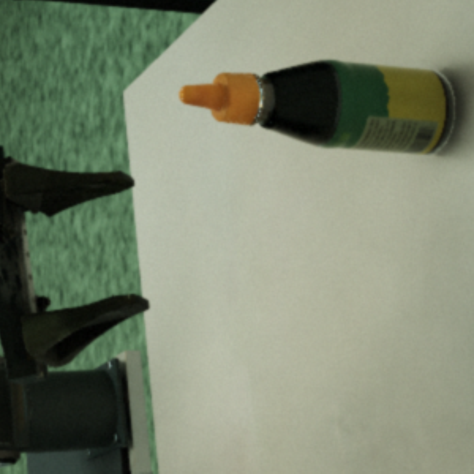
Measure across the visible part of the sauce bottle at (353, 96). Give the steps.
Actual size ≈ 5.4 cm
Endpoints: (350, 149), (356, 63)
Apparent size = √((356 - 350)² + (149 - 63)²) = 86 px
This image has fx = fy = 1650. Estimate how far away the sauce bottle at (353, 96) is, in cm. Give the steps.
Depth = focal length · actual size / apparent size = 1650 · 5.4 / 86 = 103.6 cm
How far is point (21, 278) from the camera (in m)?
1.03
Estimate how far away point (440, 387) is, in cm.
104.9
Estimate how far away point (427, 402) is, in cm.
106.2
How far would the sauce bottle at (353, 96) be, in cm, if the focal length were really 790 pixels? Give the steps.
Depth = focal length · actual size / apparent size = 790 · 5.4 / 86 = 49.6 cm
